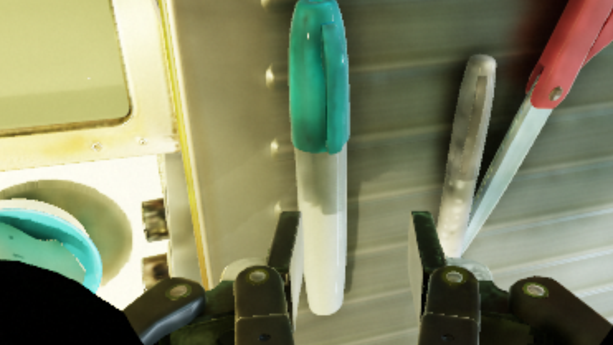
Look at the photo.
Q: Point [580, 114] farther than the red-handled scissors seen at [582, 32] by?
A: Point [580, 114] is farther by 1.6 inches.
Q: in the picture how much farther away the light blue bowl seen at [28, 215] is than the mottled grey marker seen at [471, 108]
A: Depth difference is 10.5 inches.
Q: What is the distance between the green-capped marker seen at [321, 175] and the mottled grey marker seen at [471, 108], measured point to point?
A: Estimated: 2.5 inches.
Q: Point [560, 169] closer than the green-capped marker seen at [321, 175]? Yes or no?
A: no
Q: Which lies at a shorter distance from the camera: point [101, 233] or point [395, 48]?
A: Point [395, 48], I think.
